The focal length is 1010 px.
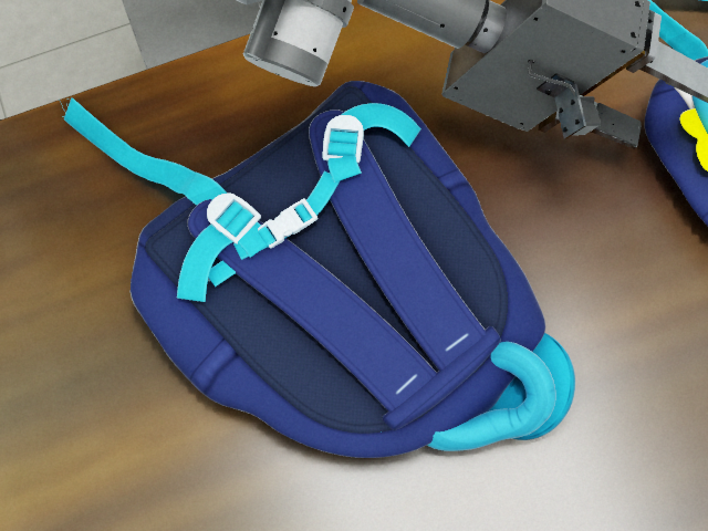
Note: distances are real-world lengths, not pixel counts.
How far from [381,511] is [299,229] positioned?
23.5cm

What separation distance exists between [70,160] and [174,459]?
30.0cm

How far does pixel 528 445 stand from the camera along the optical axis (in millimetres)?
813

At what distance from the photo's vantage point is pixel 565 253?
873 millimetres

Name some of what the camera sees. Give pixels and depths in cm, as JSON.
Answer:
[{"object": "blue backpack", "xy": [372, 237], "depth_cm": 81.7}]

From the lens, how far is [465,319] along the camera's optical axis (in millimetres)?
794

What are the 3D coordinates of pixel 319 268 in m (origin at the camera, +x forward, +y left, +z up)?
(0.817, 0.028, -0.002)

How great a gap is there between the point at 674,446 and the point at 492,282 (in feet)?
0.639

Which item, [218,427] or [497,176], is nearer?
[218,427]

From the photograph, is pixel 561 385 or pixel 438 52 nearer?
pixel 561 385

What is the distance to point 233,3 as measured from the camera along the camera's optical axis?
1489mm

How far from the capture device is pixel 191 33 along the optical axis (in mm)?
1473

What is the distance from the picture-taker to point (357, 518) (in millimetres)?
798

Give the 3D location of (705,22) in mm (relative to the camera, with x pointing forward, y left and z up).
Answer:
(954, -332, 229)

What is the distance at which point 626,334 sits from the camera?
33.21 inches

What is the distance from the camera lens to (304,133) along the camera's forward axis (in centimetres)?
86.4

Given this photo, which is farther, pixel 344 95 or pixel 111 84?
pixel 111 84

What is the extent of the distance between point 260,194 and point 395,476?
10.16 inches
